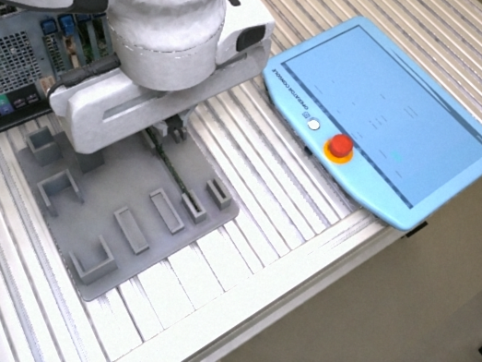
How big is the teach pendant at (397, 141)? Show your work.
Real size ~ 29.6 cm
Edge pixels: (298, 44), (453, 196)
Apparent size = sqrt((453 - 298)**2 + (196 - 44)**2) = 217 px
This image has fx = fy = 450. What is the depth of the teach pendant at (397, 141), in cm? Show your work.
Depth = focal length * real size / apparent size = 450 * 29.6 / 217 = 61.4 cm
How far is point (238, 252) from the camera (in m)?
0.558
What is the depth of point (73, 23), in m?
0.520
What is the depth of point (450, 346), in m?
1.158
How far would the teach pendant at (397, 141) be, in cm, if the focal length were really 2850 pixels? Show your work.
Depth = focal length * real size / apparent size = 2850 * 29.6 / 217 = 388.8 cm
